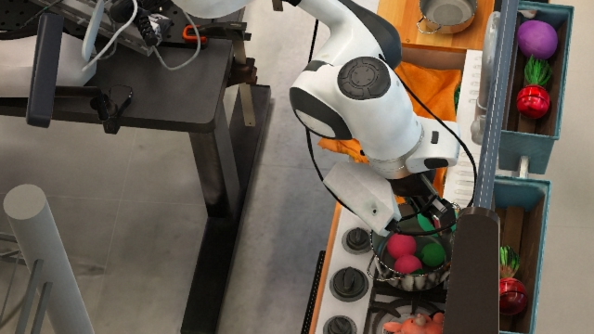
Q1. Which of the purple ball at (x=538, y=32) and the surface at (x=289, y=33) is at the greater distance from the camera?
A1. the surface at (x=289, y=33)

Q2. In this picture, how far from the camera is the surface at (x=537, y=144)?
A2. 2.29 metres

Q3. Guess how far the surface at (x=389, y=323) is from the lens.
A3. 2.25 metres

